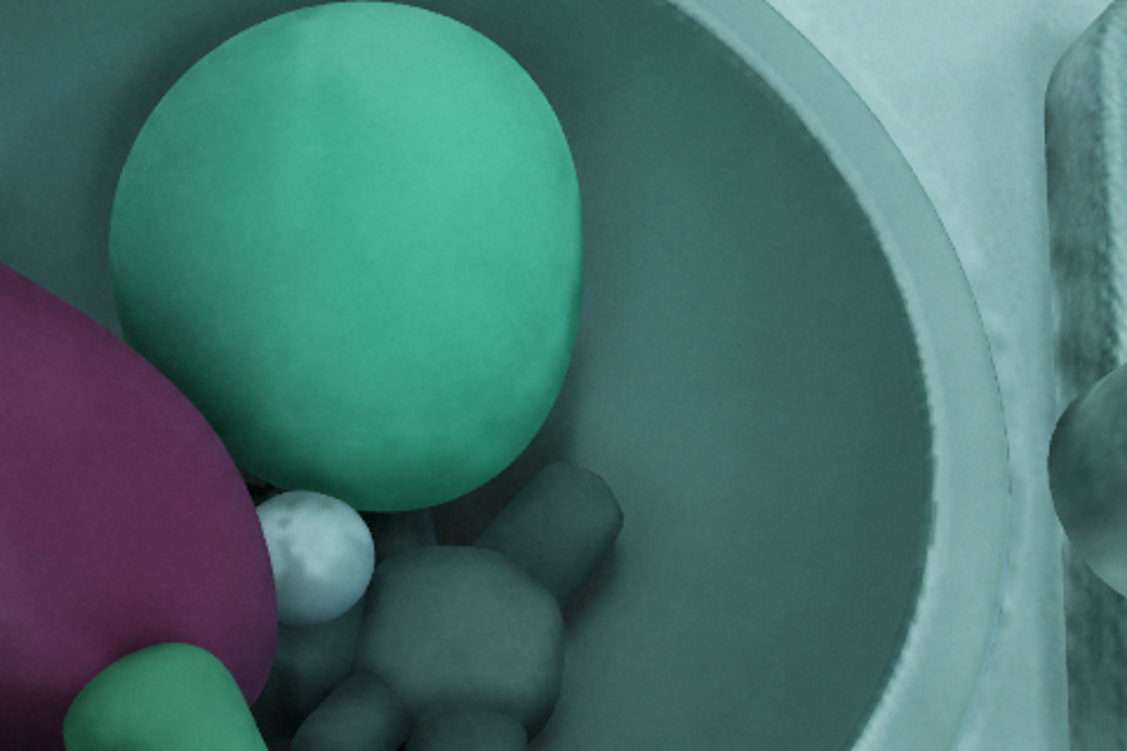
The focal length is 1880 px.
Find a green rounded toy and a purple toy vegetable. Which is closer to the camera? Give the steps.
Green rounded toy: at (377, 257), depth ~ 22.6 cm
Purple toy vegetable: at (59, 599), depth ~ 19.2 cm
Depths: 19.2 < 22.6
Answer: purple toy vegetable
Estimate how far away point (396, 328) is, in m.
0.227
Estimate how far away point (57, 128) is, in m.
0.259
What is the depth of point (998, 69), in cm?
27.4
